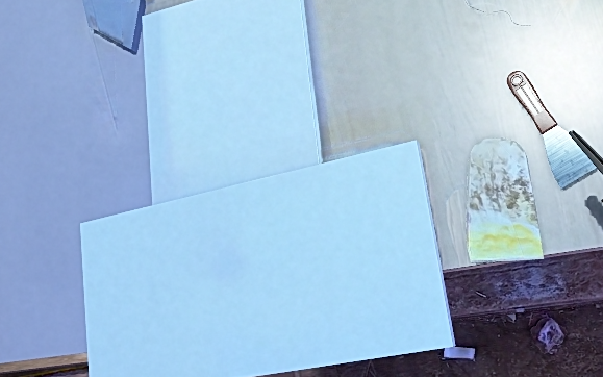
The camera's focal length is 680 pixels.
The photo places the flat mottled slab at pixel column 490, row 227 at a depth of 36.1 inches.
Ranking the scraper at pixel column 574, row 165 and the white panel at pixel column 173, row 322 by depth, the farther comes out as the white panel.
The direct distance between the surface at column 363, row 19 and the scraper at pixel column 574, row 165 works out to 15.5 inches.
The camera sees the surface at column 89, row 315 at a depth of 44.8 inches.
The camera sees the surface at column 423, row 241 at a depth of 36.3 inches.
